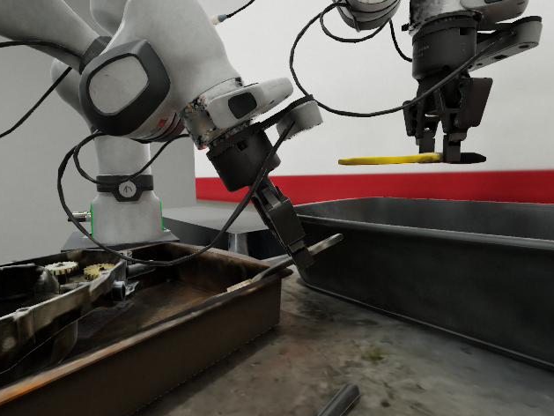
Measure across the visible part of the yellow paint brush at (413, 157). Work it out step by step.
Actual size ≈ 21.2 cm
Edge pixels: (338, 159), (486, 157)
Apparent size = √((486 - 338)² + (159 - 157)²) = 148 px
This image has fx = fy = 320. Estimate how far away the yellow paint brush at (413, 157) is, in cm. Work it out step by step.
Distance = focal length × actual size / apparent size = 320 × 21.2 / 148 = 45.8 cm
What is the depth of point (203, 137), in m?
0.359
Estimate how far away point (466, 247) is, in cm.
32.7
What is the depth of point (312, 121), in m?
0.332
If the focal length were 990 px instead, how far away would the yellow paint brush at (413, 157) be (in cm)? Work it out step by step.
Distance = focal length × actual size / apparent size = 990 × 21.2 / 148 = 141.8 cm
